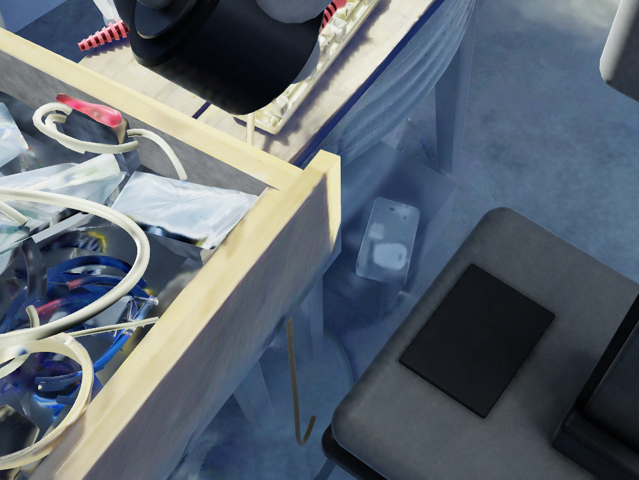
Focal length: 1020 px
Input: Who's closer to the camera, the red test probe at (x=105, y=35) or the spot at (x=447, y=300)?
Output: The red test probe at (x=105, y=35) is closer.
Input: What distance is the spot at (x=211, y=42) from the camera at?
Output: About 0.48 m from the camera.
Input: Please identify which of the spot at (x=613, y=471) and the spot at (x=51, y=396) is nearest the camera.
Output: The closer one is the spot at (x=51, y=396).
